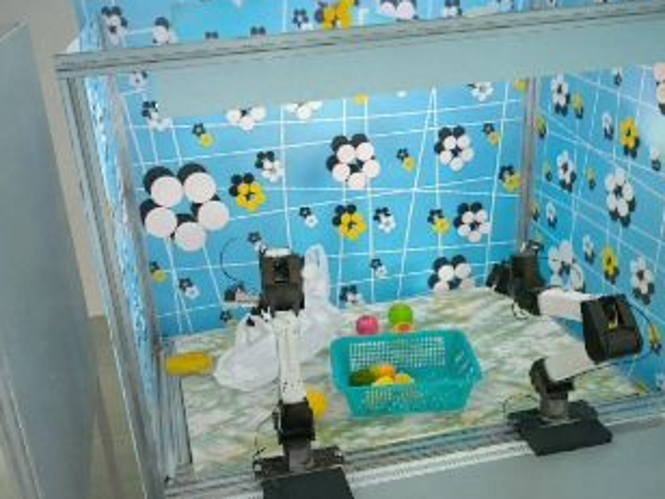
How far off is the teal plastic basket seen at column 340, row 355 from whoever took this picture? 203 centimetres.
Which of these two is further from the camera: the spot at pixel column 124, row 322, the spot at pixel column 348, row 374? The spot at pixel column 348, row 374.
For this image, is the camera closer to the spot at pixel column 644, row 426 or not, when compared with the spot at pixel column 558, row 24? Answer yes or no. No.
Distance of the spot at pixel column 247, row 301 from the lens? 199 centimetres.
What distance is there between the teal plastic basket seen at column 340, row 355 and the spot at pixel column 124, row 322? 92 centimetres.
